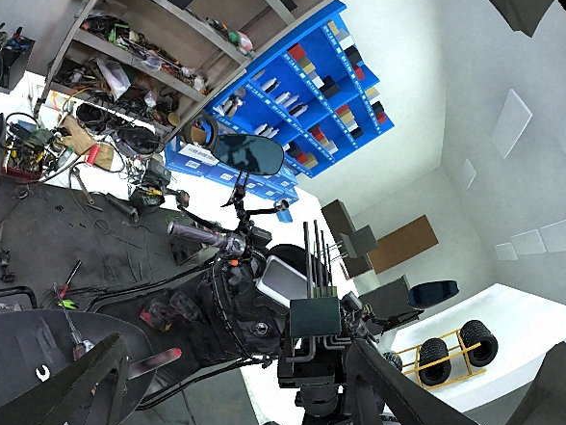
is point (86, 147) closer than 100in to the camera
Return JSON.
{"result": true}
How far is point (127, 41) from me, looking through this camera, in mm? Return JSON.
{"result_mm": 1205}
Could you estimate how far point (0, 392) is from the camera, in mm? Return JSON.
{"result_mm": 153}
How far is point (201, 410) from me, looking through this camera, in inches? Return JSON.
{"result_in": 46.4}
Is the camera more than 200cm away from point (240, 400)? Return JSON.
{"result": false}
